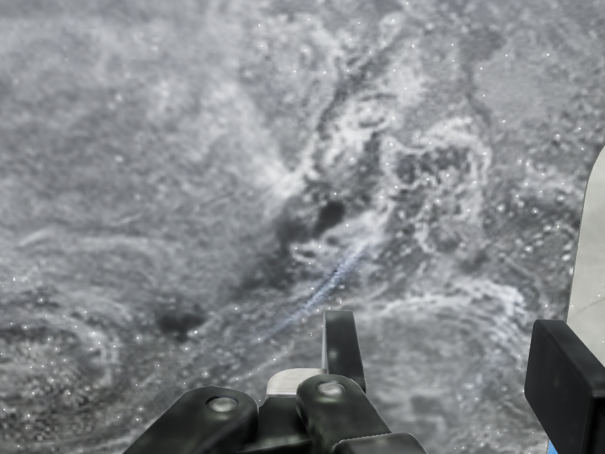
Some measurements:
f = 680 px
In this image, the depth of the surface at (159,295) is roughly 28.5cm.
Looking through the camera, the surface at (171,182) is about 27.2cm away.
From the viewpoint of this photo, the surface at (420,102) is 26.7cm away.
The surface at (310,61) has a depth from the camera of 26.1cm.
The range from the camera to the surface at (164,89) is 26.2cm.
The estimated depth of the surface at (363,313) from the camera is 29.1cm.
